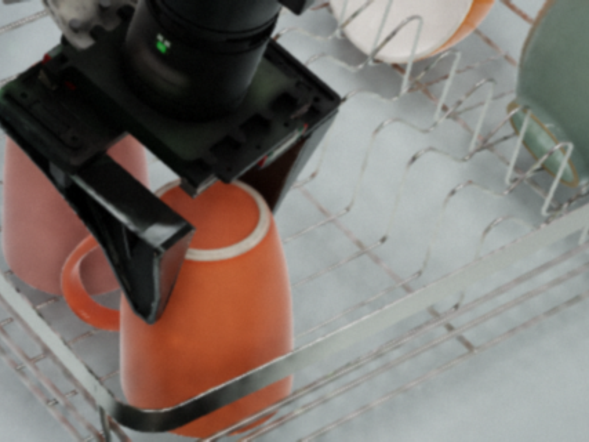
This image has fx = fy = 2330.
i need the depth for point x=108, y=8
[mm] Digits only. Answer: 1030
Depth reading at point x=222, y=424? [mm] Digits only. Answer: 1089
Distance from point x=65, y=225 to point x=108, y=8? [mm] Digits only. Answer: 149
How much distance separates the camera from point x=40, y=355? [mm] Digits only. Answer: 1143
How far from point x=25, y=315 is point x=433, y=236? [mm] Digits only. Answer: 228
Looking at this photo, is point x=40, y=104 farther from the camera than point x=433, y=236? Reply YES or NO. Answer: NO
